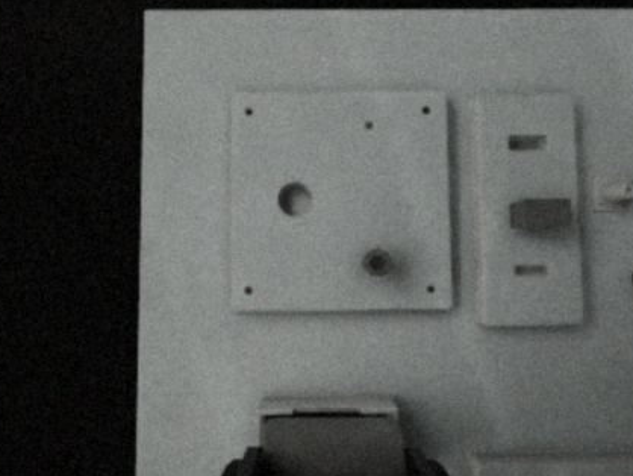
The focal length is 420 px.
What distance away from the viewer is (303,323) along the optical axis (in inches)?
8.54

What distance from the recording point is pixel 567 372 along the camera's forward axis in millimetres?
216

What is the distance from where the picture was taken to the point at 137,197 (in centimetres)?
22.7

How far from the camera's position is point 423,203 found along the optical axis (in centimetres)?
21.3

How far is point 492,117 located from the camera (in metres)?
0.216

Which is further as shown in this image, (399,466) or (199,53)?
(199,53)

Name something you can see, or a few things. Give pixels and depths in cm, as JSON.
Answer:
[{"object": "small grey stepped cylinder", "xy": [371, 261], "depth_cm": 19.6}, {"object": "grey rectangular block", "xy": [542, 216], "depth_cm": 19.7}, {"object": "thick grey cylinder", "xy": [289, 458], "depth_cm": 17.0}]

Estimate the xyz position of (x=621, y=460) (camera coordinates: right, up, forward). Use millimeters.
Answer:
(147, -107, 204)

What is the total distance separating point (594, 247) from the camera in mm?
220

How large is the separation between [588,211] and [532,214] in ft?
0.160

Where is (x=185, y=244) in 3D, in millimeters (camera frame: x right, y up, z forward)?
(-68, -4, 219)

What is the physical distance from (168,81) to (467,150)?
16.1cm

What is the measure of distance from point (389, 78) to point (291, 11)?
64 millimetres

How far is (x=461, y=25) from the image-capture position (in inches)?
8.94

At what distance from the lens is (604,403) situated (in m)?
0.215

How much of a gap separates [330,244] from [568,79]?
0.508 ft
